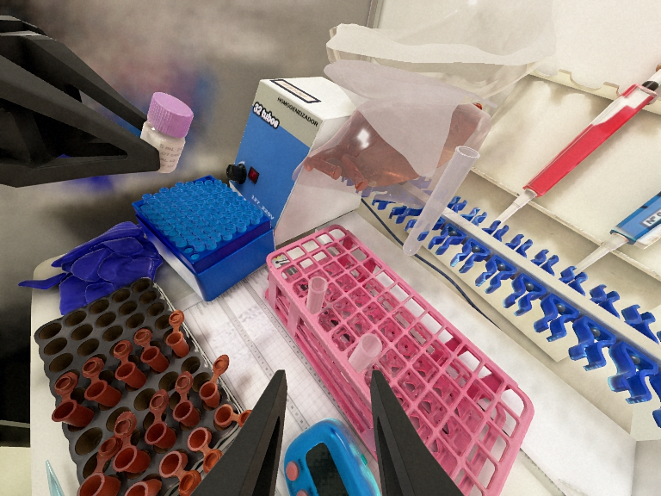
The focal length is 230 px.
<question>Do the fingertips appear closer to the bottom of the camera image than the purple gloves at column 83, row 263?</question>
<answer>Yes</answer>
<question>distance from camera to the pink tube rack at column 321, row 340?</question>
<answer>Around 7.8in</answer>
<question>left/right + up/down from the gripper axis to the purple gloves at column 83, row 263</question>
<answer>Left: 10.1in and down: 1.3in</answer>
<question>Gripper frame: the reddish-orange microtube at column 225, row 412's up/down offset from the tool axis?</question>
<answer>Down: 4.4in</answer>
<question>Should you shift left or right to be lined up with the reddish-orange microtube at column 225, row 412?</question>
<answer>Left</answer>
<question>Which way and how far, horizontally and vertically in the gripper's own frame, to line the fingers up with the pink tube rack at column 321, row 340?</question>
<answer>Left: 0.3in and down: 2.6in</answer>
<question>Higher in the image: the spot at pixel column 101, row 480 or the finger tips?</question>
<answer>The finger tips</answer>
